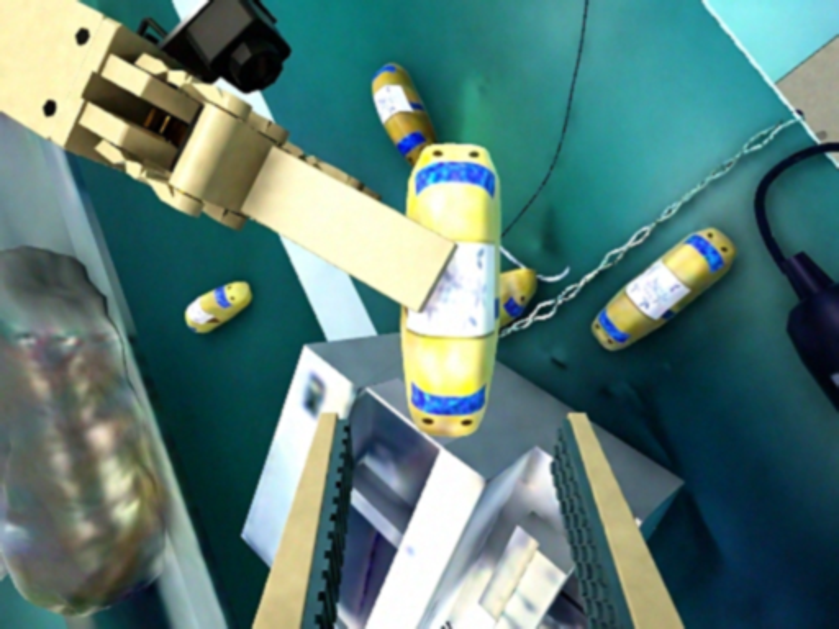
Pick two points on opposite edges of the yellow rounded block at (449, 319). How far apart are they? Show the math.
Physical size ~ 8.7 cm
Edge pixels: (448, 435), (453, 144)
Apparent size = sqrt((453 - 448)**2 + (435 - 144)**2) = 291 px
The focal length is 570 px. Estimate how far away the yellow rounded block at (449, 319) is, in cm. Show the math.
Distance from the camera = focal length * physical size / apparent size = 570 * 8.7 / 291 = 17.0 cm
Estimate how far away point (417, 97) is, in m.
0.429
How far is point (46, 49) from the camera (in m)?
0.169
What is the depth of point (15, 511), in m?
0.598
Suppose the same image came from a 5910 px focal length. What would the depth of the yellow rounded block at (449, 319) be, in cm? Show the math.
Distance from the camera = focal length * physical size / apparent size = 5910 * 8.7 / 291 = 176.7 cm
